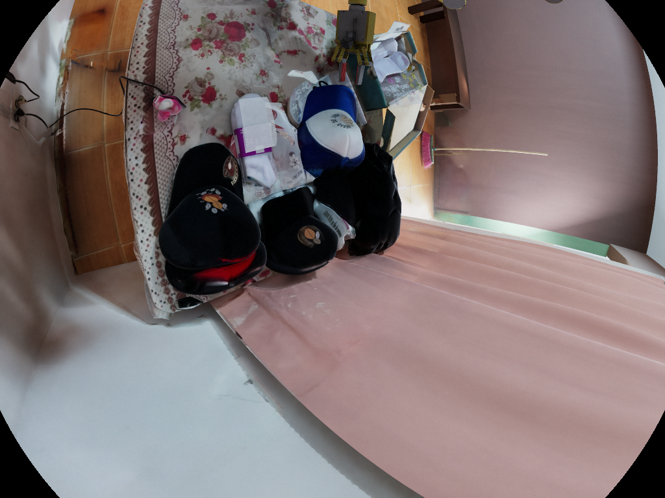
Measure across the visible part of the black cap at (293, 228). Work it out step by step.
Actual span ≈ 19.3 cm
Opposite edges: (281, 196), (310, 272)
Apparent span = √((310 − 281)² + (272 − 196)²) = 81 px
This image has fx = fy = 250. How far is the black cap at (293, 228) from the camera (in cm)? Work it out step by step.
Depth = focal length × actual span / apparent span = 250 × 19.3 / 81 = 59.6 cm
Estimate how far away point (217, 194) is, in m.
0.450
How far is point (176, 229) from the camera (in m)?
0.412
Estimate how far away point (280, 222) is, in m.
0.590
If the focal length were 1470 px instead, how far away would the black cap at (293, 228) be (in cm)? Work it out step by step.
Depth = focal length × actual span / apparent span = 1470 × 19.3 / 81 = 350.3 cm
